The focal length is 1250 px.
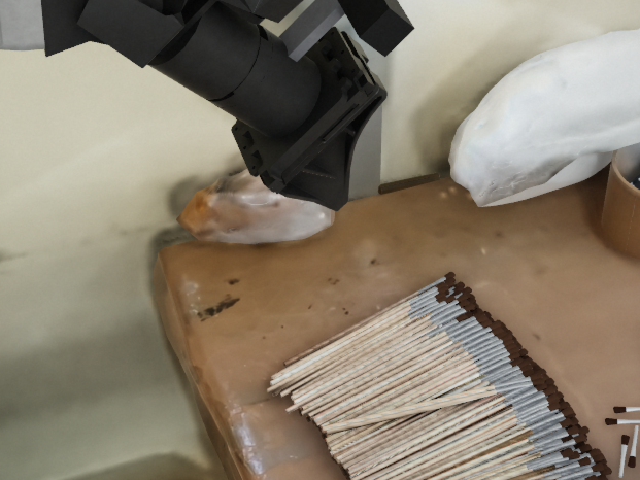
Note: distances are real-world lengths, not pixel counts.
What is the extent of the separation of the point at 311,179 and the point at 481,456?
0.862 feet

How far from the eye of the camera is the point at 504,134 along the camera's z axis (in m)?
1.075

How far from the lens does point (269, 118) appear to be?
2.574 ft

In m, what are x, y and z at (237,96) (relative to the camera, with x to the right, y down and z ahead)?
(-0.049, -0.087, 0.763)

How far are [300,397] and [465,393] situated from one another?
13.1 cm

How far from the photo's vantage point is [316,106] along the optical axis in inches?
31.14

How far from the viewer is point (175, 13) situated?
0.711 m

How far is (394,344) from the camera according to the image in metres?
1.037

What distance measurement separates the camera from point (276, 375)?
1.016m

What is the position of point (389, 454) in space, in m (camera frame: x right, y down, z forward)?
(0.052, 0.163, 0.946)

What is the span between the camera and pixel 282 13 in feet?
2.397

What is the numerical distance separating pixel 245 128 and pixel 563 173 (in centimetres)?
39.0

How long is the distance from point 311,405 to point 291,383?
2.9 cm

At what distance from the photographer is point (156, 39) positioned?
0.703m

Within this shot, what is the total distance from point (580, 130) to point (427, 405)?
304 millimetres

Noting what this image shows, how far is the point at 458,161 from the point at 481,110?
5.1 centimetres

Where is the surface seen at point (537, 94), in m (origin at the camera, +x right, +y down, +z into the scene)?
(0.190, -0.127, 1.085)

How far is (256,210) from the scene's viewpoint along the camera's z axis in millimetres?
1090
